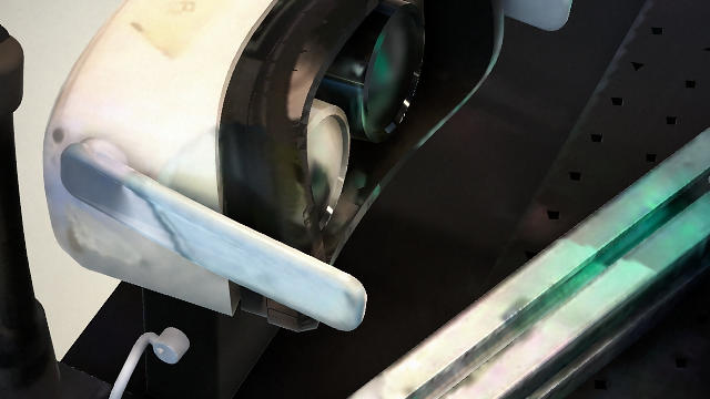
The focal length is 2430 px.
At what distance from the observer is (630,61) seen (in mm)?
1095

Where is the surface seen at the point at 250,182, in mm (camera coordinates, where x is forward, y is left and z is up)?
(821, 35, 6)

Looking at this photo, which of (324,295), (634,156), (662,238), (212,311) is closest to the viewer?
(324,295)

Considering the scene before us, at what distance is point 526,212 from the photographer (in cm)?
103.2

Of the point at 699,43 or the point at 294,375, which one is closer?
the point at 294,375

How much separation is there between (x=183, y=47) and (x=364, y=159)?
0.111 metres

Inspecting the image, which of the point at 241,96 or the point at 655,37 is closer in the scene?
the point at 241,96

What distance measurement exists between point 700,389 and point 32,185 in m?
1.134

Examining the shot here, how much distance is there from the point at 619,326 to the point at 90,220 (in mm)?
234

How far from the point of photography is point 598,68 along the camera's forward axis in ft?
3.635

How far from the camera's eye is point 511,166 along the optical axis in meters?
1.066

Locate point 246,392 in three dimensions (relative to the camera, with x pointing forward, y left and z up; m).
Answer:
(0.978, 0.043, -0.078)

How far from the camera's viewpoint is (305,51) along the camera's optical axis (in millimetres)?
851

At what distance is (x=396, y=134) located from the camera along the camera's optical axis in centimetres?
94.5

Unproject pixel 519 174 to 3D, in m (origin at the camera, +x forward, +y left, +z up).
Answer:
(1.063, -0.072, 0.011)

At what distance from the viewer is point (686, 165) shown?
99.9cm

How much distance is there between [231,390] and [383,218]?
11.9 cm

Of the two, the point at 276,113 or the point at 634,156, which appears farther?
the point at 634,156

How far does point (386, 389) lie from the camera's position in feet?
3.008

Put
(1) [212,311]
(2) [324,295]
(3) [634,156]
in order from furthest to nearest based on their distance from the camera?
(3) [634,156] → (1) [212,311] → (2) [324,295]

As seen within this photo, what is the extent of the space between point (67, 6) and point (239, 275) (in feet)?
4.528

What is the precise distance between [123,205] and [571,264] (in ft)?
0.677

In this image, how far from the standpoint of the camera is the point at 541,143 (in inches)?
42.35
